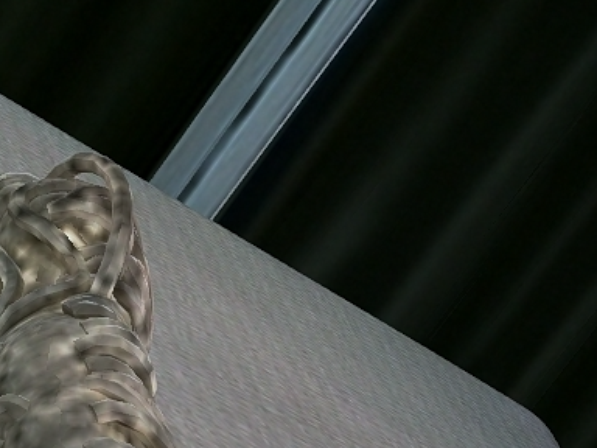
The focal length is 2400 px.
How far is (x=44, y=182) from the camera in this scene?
46.2 centimetres

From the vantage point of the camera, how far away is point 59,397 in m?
0.406

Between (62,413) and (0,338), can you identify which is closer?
(62,413)

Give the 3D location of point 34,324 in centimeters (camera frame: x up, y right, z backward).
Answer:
(-1.8, -4.7, -42.7)

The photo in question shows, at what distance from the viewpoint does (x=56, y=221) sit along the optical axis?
452mm

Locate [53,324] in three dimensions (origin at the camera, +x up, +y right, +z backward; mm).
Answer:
(-18, -43, -424)

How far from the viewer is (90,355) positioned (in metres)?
0.417

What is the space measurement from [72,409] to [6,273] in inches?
1.98

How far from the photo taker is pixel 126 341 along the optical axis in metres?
0.419

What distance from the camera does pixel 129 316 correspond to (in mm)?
440

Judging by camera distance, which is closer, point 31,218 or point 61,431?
point 61,431

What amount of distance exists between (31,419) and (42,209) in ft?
0.204

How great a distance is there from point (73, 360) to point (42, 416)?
16 millimetres

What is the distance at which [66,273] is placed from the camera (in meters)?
0.447

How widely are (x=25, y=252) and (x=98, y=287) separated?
2.1cm

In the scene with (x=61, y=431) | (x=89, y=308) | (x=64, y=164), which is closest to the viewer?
(x=61, y=431)

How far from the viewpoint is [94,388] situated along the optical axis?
0.409m

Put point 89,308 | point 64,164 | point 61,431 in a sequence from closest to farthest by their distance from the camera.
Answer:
point 61,431 < point 89,308 < point 64,164

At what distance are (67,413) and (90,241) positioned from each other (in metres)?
0.056

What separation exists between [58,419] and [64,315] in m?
0.033

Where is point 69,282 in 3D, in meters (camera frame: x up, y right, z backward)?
(-0.011, -0.042, -0.437)

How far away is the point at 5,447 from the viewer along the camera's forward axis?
1.329ft

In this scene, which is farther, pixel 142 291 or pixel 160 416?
pixel 142 291
